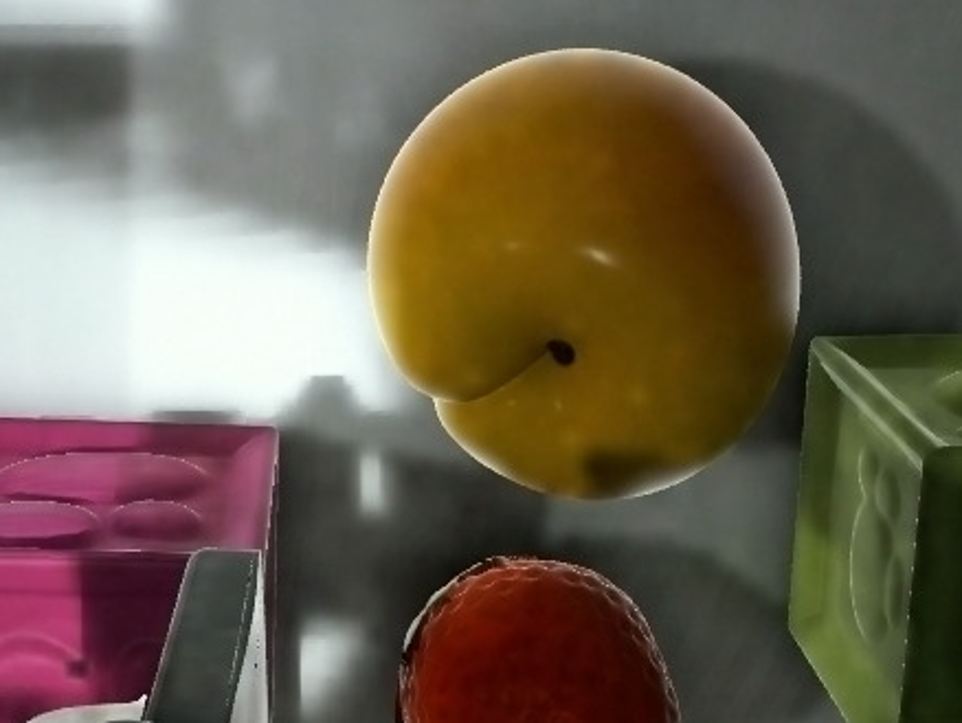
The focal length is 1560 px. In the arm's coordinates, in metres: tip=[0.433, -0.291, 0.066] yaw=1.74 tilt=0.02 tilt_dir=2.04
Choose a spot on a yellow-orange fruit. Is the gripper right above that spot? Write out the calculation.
Yellow-orange fruit: at (638, 297)
Spot straight below the gripper: (605, 456)
Offset right in the image ≈ 0.001 m
Offset up in the image ≈ 0.023 m
Image right, in the arm's axes = (cos(yaw), sin(yaw)) = (cos(1.74), sin(1.74)) = (-0.168, 0.986)
Image up, in the arm's axes = (-sin(yaw), cos(yaw)) = (-0.986, -0.168)
Move = offset right × image right + offset up × image up = 0.001 × (-0.168, 0.986) + 0.023 × (-0.986, -0.168) = (-0.023, -0.003) m
Goal = tip + move = (0.433, -0.291) + (-0.023, -0.003) = (0.410, -0.294) m
Distance to move = √((-0.023)² + (-0.003)²) = 0.023 m
Lined up (within 0.02 m)? 0.023 ≥ 0.02, so no
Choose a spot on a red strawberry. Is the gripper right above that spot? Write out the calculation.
Red strawberry: at (543, 666)
Spot straight below the gripper: (605, 456)
Offset right in the image ≈ -0.006 m
Offset up in the image ≈ -0.039 m
Image right, in the arm's axes = (cos(yaw), sin(yaw)) = (cos(1.74), sin(1.74)) = (-0.168, 0.986)
Image up, in the arm's axes = (-sin(yaw), cos(yaw)) = (-0.986, -0.168)
Move = offset right × image right + offset up × image up = -0.006 × (-0.168, 0.986) + (-0.039) × (-0.986, -0.168) = (0.039, 0.001) m
Goal = tip + move = (0.433, -0.291) + (0.039, 0.001) = (0.472, -0.290) m
Distance to move = √(0.039² + 0.001²) = 0.039 m
Lined up (within 0.02 m)? 0.039 ≥ 0.02, so no
